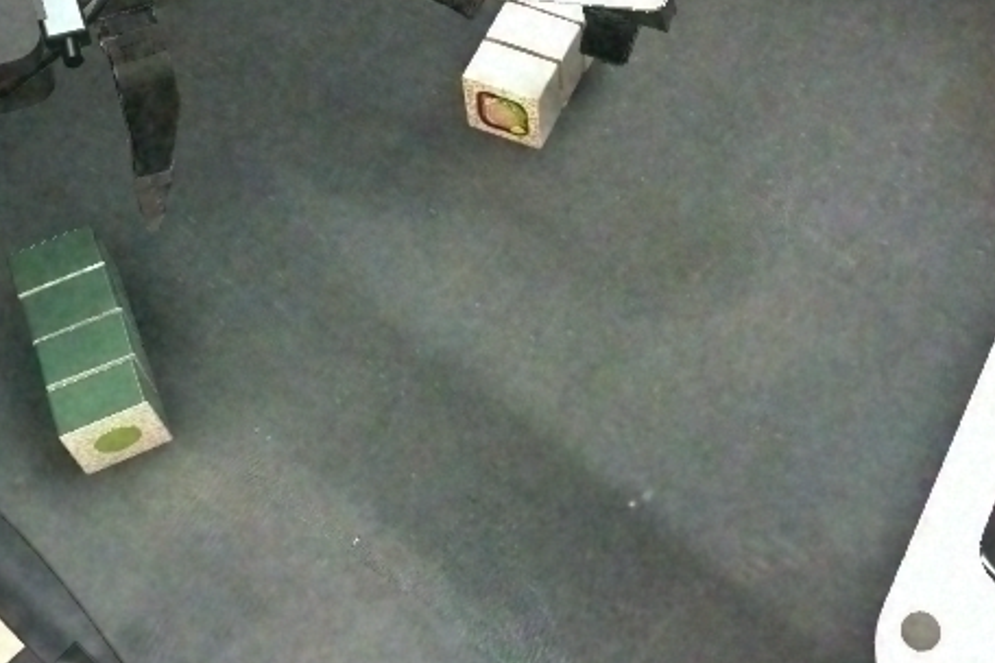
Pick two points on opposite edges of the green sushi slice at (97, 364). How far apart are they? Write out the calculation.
Actual span: about 4.0 cm
Edges: (43, 383), (143, 349)
Span in the image = sqrt((143 - 43)^2 + (383 - 349)^2) = 106 px
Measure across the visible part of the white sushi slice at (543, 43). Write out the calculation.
Actual span: about 4.7 cm
Edges: (503, 6), (580, 76)
Span in the image = sqrt((580 - 503)^2 + (76 - 6)^2) = 104 px
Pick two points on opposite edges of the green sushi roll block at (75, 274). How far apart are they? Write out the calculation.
Actual span: about 4.2 cm
Edges: (17, 296), (113, 261)
Span in the image = sqrt((113 - 17)^2 + (296 - 261)^2) = 102 px
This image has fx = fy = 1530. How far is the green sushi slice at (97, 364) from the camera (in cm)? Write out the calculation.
Distance = focal length * actual span / span in the image = 1530 * 4.0 / 106 = 57.7 cm
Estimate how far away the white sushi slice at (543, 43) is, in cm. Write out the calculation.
Distance = focal length * actual span / span in the image = 1530 * 4.7 / 104 = 69.1 cm
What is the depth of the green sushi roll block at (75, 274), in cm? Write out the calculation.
Distance = focal length * actual span / span in the image = 1530 * 4.2 / 102 = 63.0 cm
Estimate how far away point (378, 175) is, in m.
0.671
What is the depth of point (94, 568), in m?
0.584
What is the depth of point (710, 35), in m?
0.698
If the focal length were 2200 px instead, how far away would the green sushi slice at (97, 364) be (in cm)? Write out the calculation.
Distance = focal length * actual span / span in the image = 2200 * 4.0 / 106 = 83.0 cm
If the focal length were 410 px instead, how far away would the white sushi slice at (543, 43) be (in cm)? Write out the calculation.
Distance = focal length * actual span / span in the image = 410 * 4.7 / 104 = 18.5 cm
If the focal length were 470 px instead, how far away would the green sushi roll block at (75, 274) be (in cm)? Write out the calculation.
Distance = focal length * actual span / span in the image = 470 * 4.2 / 102 = 19.4 cm
